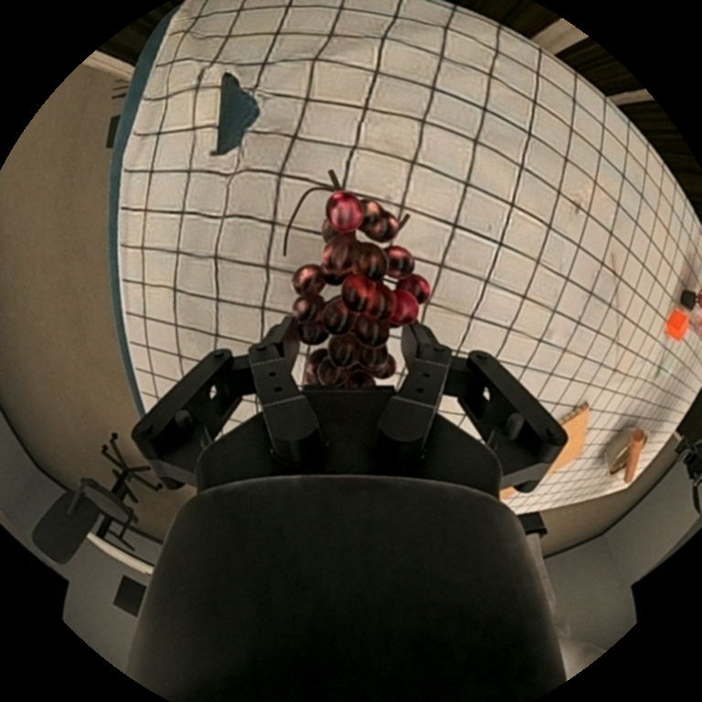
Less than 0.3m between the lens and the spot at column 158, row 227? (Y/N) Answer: Y.
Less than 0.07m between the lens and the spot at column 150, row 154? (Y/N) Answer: N.
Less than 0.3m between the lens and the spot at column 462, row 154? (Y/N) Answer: Y.
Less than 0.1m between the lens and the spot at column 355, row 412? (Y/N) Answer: Y.
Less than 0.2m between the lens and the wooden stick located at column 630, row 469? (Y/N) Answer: N.
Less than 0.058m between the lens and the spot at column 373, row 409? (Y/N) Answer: N.
